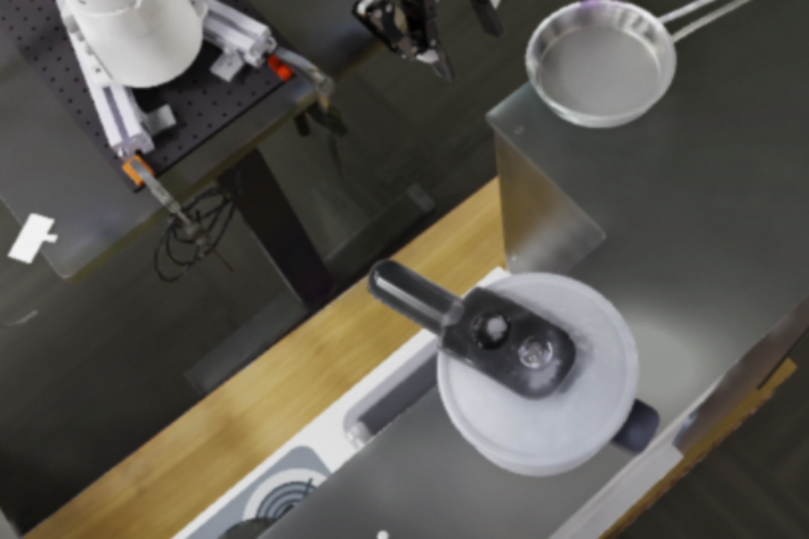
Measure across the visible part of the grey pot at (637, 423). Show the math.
Real size ≈ 3.4 cm
Opposite edges: (624, 451), (651, 406)
Size in pixels = √((651 - 624)² + (451 - 406)²) = 52 px
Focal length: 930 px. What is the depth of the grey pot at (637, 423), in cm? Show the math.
Depth = focal length × real size / size in pixels = 930 × 3.4 / 52 = 60.8 cm
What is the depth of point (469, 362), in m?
0.597
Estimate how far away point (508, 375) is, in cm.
59.0
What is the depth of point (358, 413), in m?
1.069
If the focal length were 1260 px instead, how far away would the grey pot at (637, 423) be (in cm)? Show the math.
Depth = focal length × real size / size in pixels = 1260 × 3.4 / 52 = 82.4 cm
